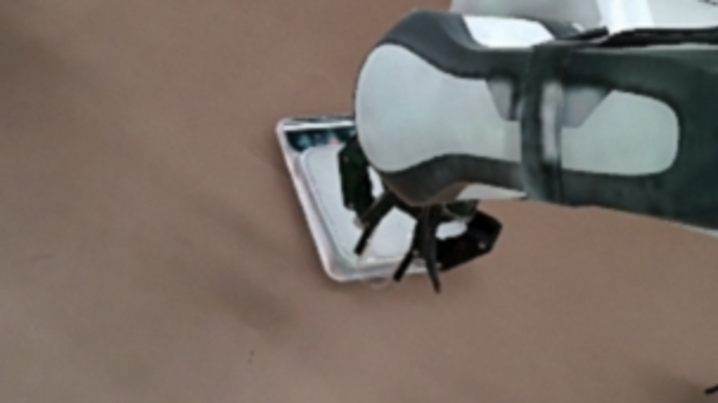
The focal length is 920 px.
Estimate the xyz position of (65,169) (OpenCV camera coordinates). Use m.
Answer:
(-0.276, -0.031, 0.872)

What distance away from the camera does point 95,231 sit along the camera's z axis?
0.84 m

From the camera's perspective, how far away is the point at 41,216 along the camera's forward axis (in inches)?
32.87

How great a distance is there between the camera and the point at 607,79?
336 millimetres

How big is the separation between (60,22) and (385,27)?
383 millimetres

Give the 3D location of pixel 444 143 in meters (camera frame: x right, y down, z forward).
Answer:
(0.039, -0.027, 0.419)

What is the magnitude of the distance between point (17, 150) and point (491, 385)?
495mm

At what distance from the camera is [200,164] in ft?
3.03

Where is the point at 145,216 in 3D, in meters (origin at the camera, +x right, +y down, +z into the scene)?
(-0.199, 0.014, 0.867)

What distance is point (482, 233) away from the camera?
2.247 ft

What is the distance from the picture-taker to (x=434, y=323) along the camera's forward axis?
2.923 ft

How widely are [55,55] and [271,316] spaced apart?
14.26 inches

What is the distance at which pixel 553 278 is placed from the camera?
0.97 m

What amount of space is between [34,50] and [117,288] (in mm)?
292

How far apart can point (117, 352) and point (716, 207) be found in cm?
58.7

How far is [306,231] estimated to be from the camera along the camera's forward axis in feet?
2.99

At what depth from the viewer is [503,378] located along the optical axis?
87.7cm
